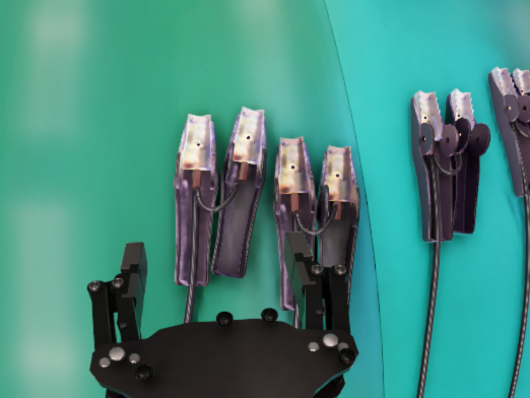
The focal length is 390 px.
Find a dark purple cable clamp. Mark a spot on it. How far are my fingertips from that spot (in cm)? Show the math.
Where the fingertips would meet: at (215, 249), depth ≈ 18.4 cm
Dark purple cable clamp: at (189, 206), depth ≈ 26.9 cm
Ahead = object depth − fingertip depth = 26.9 − 18.4 = 8.5 cm
Right of the fingertips ≈ -1.8 cm
Down from the fingertips ≈ -1.0 cm
Total distance = √(ahead² + right² + down²) = √(8.5² + (-1.8)² + (-1.0)²) = 8.7 cm
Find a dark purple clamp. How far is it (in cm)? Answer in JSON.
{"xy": [444, 193], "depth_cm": 26.3}
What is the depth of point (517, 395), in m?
0.221
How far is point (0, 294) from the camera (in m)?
0.251
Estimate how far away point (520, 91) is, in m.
0.281
